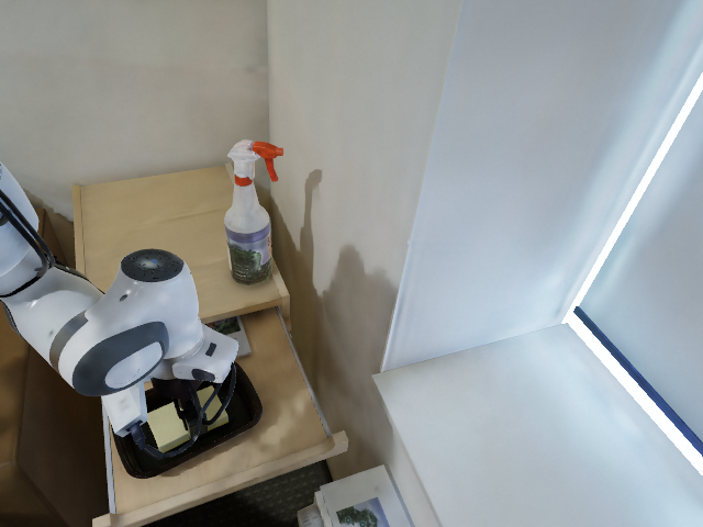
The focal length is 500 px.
Looking through the camera, the spot at (466, 306) is about 32.0 in away.
The spray bottle at pixel (249, 231) has a depth from the camera of 36.8 in.
The photo places the spot at (307, 435) at a depth of 33.0 in.
The estimated distance from the spray bottle at pixel (249, 231) to the spot at (466, 306) is 16.4 in.
The photo places the spot at (359, 125) at a depth of 29.6 in.
The distance between the camera and the spot at (479, 366) comes out to 34.6 in.
